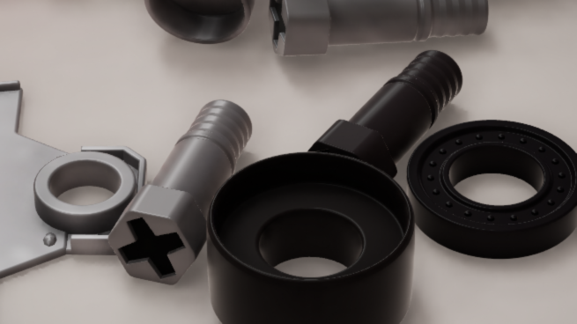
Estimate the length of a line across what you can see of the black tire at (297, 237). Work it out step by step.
True size ~ 4.4 cm
Endpoints: (207, 237), (414, 237)
Size in pixels = 414 - 207 = 207 px
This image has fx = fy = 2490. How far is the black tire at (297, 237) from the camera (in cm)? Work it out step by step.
Depth = focal length * true size / size in pixels = 2490 * 4.4 / 207 = 52.9 cm
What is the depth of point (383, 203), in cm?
55.0
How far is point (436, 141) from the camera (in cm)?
58.0
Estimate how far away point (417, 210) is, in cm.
56.5
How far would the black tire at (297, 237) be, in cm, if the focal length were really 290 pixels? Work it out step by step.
Depth = focal length * true size / size in pixels = 290 * 4.4 / 207 = 6.2 cm
